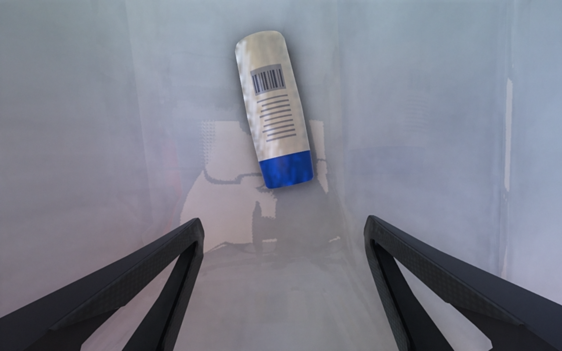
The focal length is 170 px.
point x=379, y=193 / the white bottle seen at x=268, y=82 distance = 146 mm
point x=308, y=17 z distance from camera = 187 mm
distance from point x=119, y=292 to point x=308, y=17 = 260 mm
the white bottle seen at x=268, y=82 depth value = 164 mm
